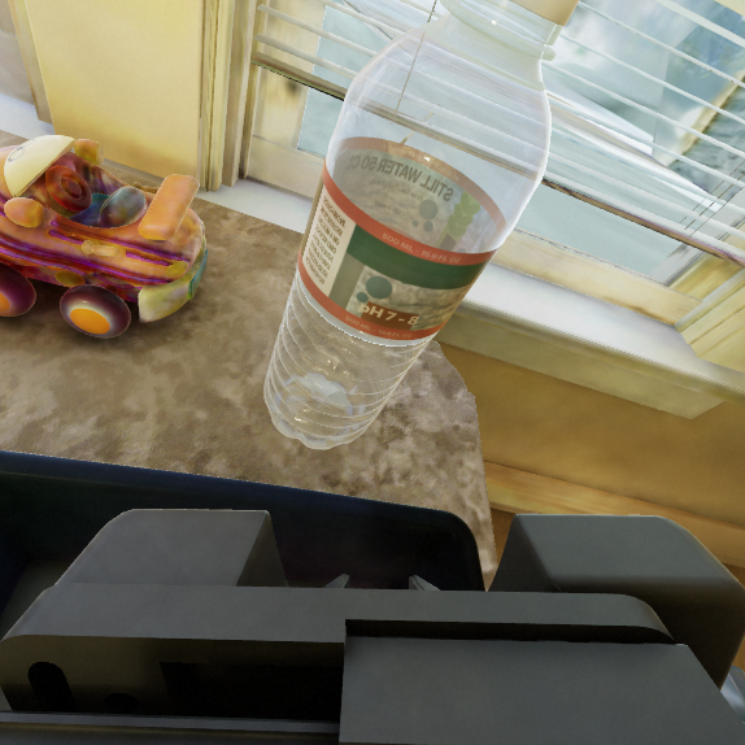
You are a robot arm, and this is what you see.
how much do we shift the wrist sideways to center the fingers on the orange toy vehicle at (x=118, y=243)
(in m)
left: 0.124
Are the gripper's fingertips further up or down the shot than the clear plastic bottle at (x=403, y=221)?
Down.
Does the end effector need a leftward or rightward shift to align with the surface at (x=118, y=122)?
left
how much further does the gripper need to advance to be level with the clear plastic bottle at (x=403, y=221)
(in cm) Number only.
0.6
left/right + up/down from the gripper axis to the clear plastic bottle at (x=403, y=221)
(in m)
right: 0.004 and up: 0.124
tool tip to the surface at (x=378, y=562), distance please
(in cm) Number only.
1.6
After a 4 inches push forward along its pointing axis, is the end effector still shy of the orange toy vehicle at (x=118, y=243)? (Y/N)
N.
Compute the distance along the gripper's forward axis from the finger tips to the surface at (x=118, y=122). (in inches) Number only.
11.3
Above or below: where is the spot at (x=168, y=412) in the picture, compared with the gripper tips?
Above.
